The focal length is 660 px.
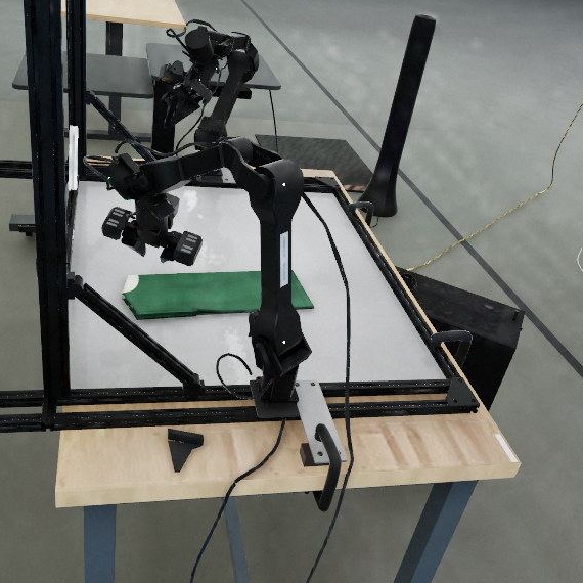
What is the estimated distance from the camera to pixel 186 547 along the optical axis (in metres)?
1.766

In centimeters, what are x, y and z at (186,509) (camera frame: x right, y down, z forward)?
(-29.6, 61.7, 186.7)

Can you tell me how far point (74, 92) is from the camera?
164.2 cm

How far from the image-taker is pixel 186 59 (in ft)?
7.431

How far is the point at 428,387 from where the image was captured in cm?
124.8

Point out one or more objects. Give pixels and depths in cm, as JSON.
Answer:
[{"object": "small dark bracket", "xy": [190, 440], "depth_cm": 105.2}]

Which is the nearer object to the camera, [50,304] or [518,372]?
[50,304]

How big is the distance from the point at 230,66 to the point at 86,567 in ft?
4.384

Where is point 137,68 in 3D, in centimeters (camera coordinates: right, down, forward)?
(-53.4, -77.5, 228.3)

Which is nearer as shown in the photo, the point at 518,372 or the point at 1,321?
the point at 1,321

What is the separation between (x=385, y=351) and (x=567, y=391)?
1.590m

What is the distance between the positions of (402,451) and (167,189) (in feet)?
1.949

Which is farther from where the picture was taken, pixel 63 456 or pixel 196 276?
pixel 196 276

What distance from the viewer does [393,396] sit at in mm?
1238

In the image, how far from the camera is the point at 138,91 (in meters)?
2.074

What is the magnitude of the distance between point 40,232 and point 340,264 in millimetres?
452

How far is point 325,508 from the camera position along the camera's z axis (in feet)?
3.478

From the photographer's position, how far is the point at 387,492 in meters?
2.043
